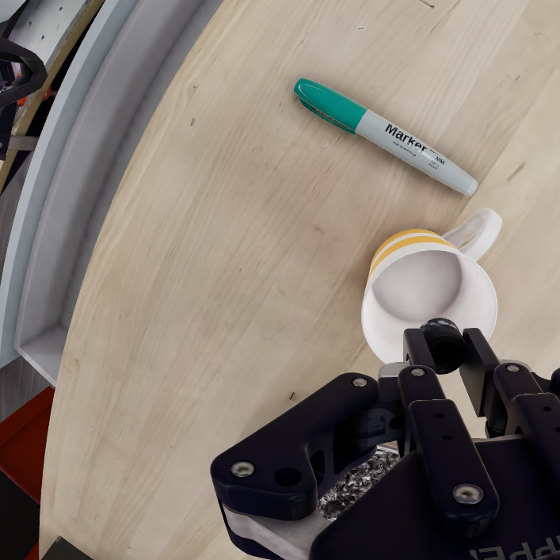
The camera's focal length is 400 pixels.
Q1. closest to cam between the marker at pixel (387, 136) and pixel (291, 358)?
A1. The marker at pixel (387, 136).

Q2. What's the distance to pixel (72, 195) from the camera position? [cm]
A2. 43.4 cm.

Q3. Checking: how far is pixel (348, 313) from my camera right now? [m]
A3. 0.290 m.

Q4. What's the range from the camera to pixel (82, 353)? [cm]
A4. 36.6 cm.

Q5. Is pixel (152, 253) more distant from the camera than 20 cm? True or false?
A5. True.

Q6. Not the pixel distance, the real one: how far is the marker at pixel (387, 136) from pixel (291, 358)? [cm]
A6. 18.1 cm.

